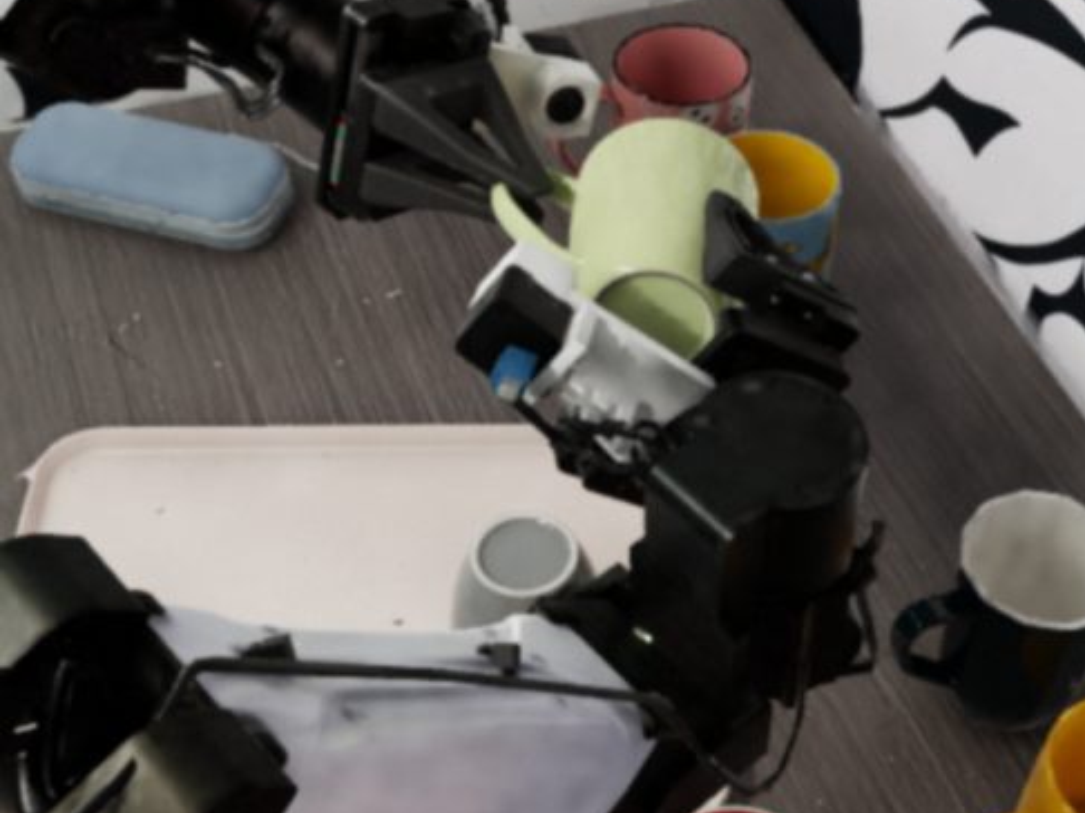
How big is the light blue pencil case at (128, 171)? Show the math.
Actual size ≈ 17.8 cm
Edge pixels: (13, 148), (290, 204)
Apparent size = √((290 − 13)² + (204 − 148)²) = 283 px
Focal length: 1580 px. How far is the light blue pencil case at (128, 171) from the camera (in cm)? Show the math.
Distance from the camera = focal length × actual size ÷ apparent size = 1580 × 17.8 ÷ 283 = 99.4 cm
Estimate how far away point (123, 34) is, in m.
0.70
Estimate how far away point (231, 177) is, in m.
1.01
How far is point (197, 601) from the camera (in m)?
0.85
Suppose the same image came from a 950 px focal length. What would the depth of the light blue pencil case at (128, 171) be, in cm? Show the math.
Distance from the camera = focal length × actual size ÷ apparent size = 950 × 17.8 ÷ 283 = 59.8 cm
